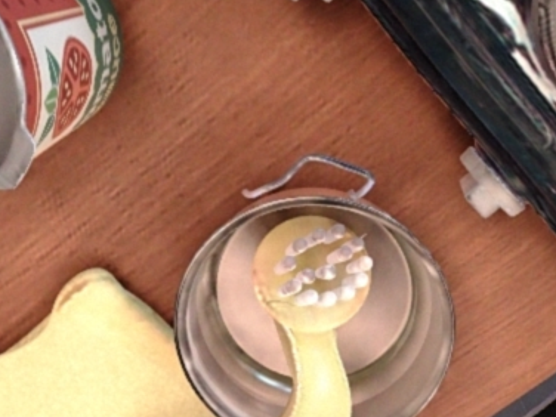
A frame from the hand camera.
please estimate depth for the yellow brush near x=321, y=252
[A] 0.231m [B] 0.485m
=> [A]
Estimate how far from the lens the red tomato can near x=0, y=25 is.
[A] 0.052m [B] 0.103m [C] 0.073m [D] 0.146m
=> [D]
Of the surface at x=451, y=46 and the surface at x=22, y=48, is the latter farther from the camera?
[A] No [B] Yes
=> [A]
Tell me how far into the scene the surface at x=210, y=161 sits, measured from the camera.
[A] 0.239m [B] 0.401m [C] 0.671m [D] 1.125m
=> [A]
